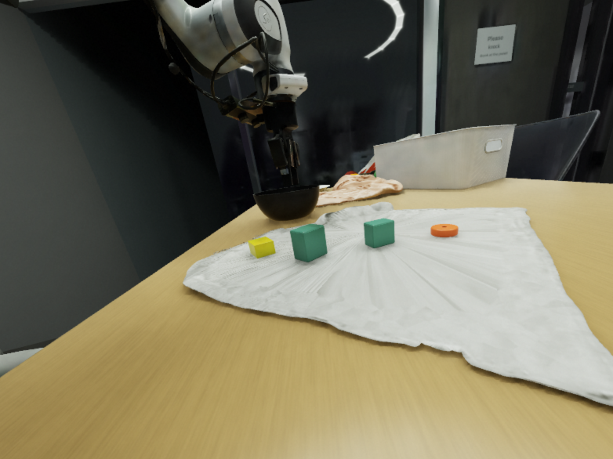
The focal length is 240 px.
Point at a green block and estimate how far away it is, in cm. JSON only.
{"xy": [310, 249], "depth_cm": 31.1}
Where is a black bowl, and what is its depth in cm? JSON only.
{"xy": [266, 200], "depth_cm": 55.5}
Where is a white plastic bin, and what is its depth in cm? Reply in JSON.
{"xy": [429, 153], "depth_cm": 75.4}
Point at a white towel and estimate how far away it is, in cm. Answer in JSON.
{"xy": [489, 262], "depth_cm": 25.2}
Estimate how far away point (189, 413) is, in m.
0.134
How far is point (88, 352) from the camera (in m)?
0.199
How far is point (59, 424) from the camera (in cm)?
13.8
